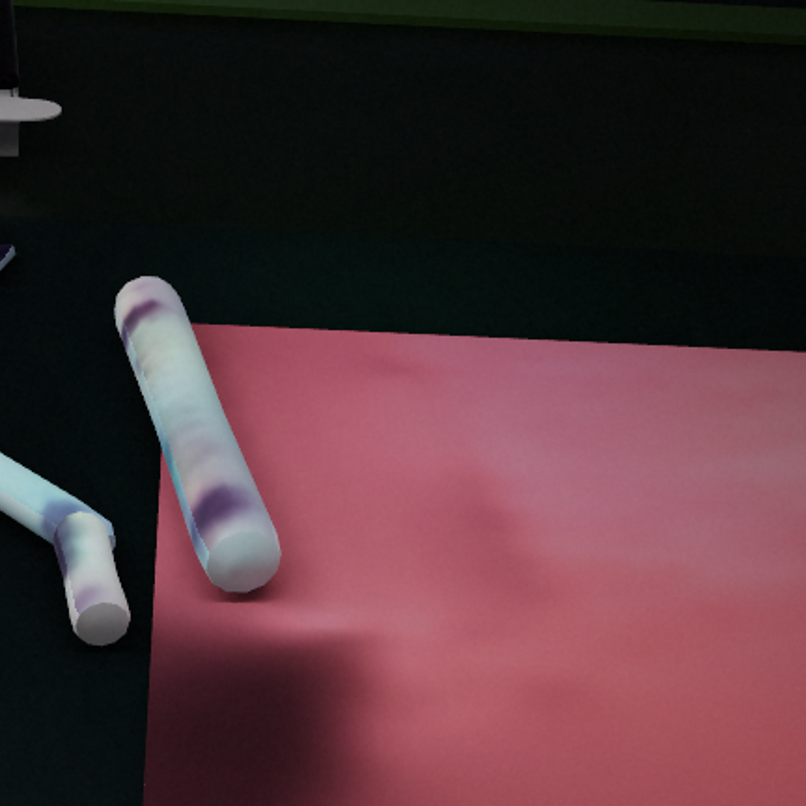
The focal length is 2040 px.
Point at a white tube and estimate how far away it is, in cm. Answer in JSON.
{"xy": [252, 549], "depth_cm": 75.5}
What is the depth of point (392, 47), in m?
1.267
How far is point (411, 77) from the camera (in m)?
1.227
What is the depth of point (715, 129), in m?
1.176
